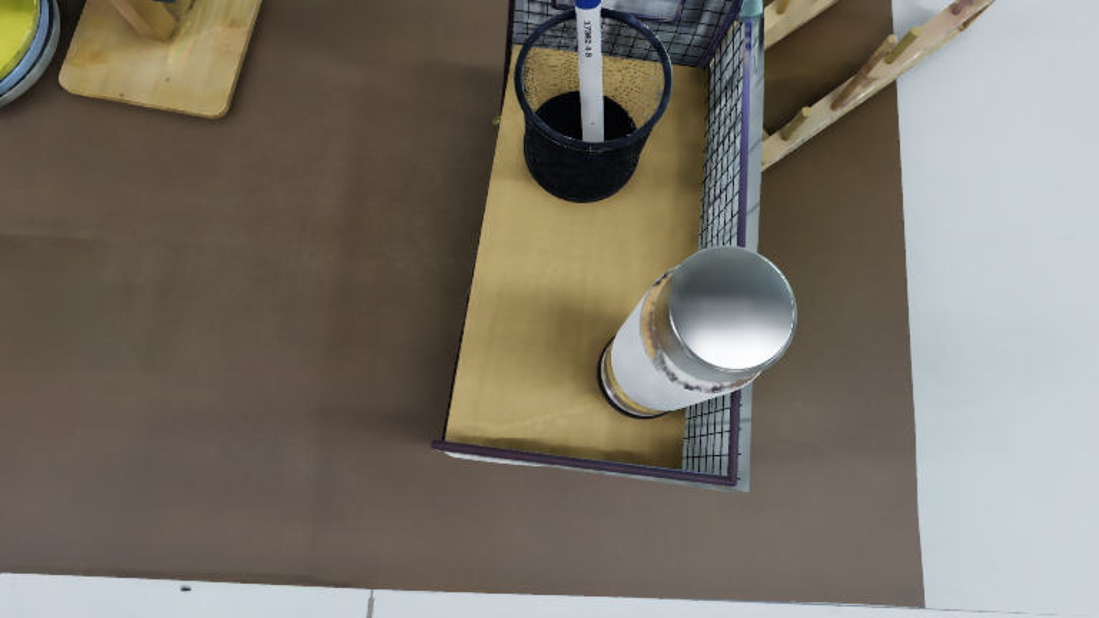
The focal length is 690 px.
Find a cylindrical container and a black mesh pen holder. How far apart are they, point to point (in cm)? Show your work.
Cylindrical container: pixel (641, 374), depth ≈ 32.0 cm
Black mesh pen holder: pixel (621, 145), depth ≈ 38.7 cm
Offset across the image ≈ 12.2 cm
Depth offset = 38.7 − 32.0 = 6.7 cm
Distance = √(offset across the image² + depth offset²) = √(12.2² + 6.7²) = 13.9 cm
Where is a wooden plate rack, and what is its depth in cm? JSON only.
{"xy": [939, 26], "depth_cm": 61.7}
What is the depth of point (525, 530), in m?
0.59
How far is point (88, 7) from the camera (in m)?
0.66
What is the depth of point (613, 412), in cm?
45.4
